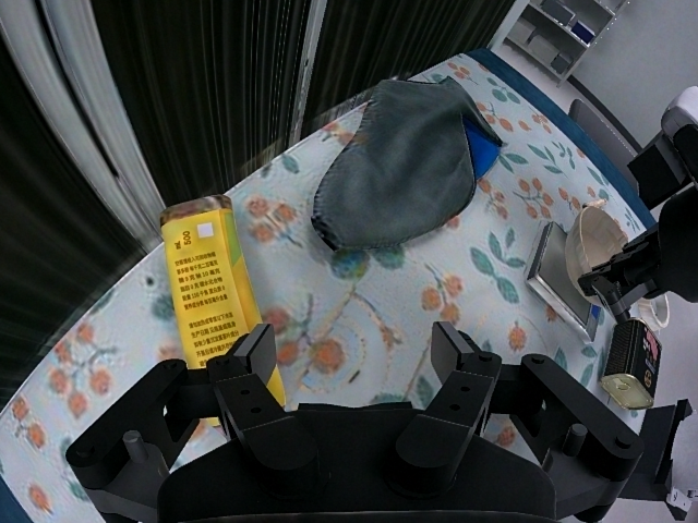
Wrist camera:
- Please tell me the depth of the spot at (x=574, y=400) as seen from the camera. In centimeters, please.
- 6.9 cm
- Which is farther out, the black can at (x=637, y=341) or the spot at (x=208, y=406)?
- the black can at (x=637, y=341)
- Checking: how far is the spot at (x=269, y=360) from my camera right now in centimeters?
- 13.6 cm
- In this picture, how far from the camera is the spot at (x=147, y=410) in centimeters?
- 7.0 cm
